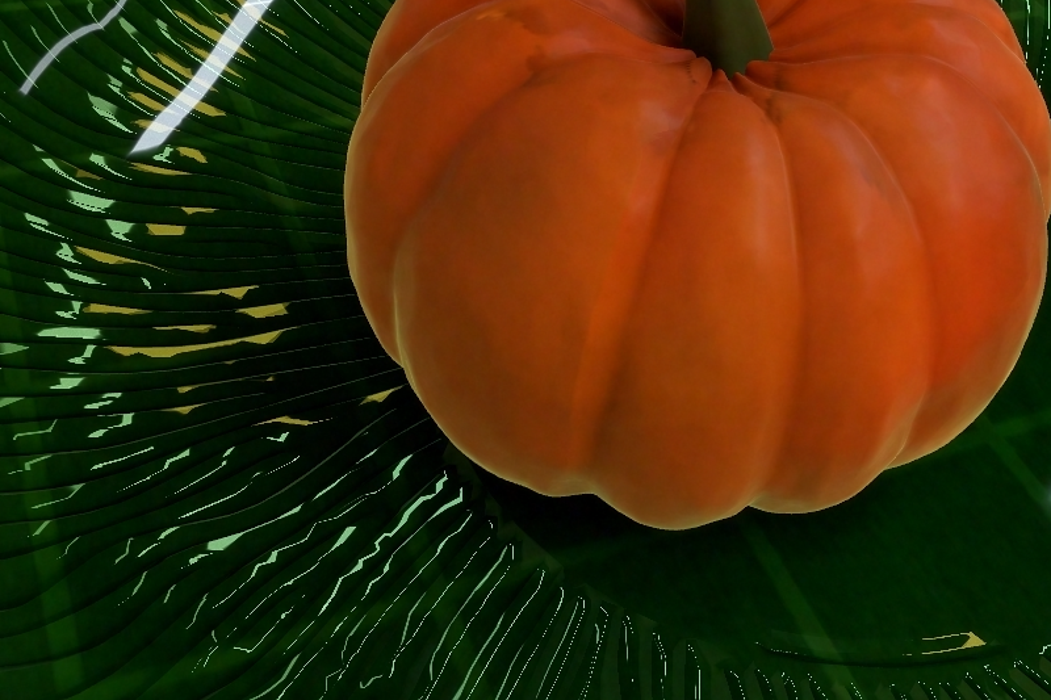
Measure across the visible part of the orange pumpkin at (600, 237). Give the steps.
Actual size ≈ 7.5 cm
Edge pixels: (346, 237), (1047, 237)
Apparent size = 1047 - 346 = 701 px
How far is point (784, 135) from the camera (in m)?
0.14
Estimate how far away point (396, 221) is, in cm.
14.5
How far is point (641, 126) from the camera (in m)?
0.13
